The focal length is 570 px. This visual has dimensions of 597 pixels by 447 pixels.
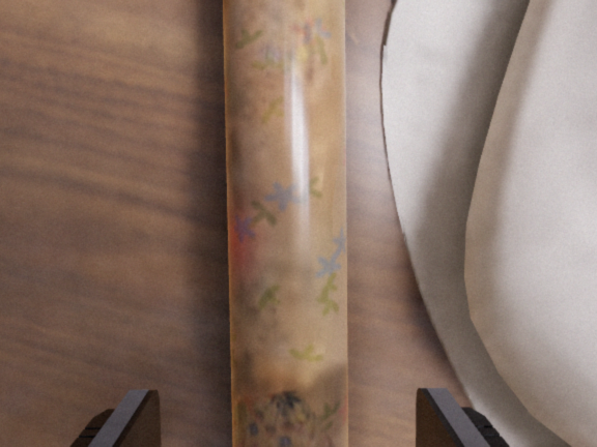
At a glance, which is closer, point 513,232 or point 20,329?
point 513,232

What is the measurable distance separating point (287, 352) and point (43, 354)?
0.098m

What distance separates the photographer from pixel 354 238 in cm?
20.2

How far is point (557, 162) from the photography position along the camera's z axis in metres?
0.154

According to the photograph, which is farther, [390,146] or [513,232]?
[390,146]

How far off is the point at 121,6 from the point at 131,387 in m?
0.136

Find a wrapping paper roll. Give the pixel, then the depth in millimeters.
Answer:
[300,254], 164 millimeters

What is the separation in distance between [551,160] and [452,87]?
0.170 ft

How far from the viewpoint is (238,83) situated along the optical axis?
0.165 m

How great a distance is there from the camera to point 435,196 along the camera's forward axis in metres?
0.198

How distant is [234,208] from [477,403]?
0.372 feet

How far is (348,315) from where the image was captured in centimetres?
20.4

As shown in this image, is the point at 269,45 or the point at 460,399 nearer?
the point at 269,45

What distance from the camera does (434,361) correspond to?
20.5 cm

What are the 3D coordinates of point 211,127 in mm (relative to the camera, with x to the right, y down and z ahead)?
(-31, -34, 198)

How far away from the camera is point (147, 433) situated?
0.442 feet

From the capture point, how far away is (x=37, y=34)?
0.195 meters

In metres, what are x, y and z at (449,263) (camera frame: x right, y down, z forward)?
(0.053, 0.014, 0.200)
